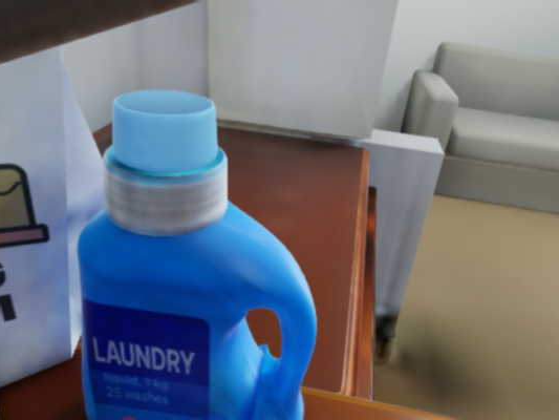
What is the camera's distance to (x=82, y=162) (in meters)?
0.35

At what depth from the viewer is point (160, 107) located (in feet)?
0.68

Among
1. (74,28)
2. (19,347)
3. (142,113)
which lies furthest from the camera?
(19,347)

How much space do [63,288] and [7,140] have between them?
11.4cm

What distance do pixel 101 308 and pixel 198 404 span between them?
8.6cm

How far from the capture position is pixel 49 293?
31.6 centimetres

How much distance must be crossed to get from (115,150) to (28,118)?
0.08 m

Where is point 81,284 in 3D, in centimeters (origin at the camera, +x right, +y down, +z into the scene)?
(-10.8, 4.0, 24.3)

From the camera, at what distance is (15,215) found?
27.8cm

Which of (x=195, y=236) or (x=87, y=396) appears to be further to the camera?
(x=87, y=396)

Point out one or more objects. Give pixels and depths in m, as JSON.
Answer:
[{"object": "blue detergent bottle", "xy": [183, 297], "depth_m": 0.232}]

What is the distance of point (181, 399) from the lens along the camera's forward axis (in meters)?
0.27

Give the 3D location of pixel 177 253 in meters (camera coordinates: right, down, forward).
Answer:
(-0.051, 0.022, 0.222)

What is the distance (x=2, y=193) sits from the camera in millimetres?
269

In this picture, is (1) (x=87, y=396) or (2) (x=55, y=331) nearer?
(1) (x=87, y=396)

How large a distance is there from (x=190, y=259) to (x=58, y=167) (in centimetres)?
11.4

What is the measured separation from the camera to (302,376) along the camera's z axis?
10.97 inches

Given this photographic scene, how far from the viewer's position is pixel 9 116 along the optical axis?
251 mm
